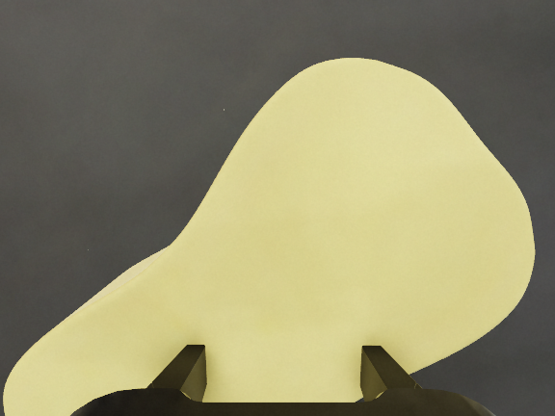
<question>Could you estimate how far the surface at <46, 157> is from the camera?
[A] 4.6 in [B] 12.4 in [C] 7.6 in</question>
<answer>B</answer>
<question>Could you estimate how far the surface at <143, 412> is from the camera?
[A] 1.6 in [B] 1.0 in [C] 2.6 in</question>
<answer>B</answer>
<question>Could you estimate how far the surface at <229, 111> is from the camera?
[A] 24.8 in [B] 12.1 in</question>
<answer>B</answer>
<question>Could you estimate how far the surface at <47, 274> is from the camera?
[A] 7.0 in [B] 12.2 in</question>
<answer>B</answer>
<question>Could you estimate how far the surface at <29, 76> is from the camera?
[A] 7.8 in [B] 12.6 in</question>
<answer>B</answer>
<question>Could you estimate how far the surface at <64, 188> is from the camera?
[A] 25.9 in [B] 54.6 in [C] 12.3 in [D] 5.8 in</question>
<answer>C</answer>
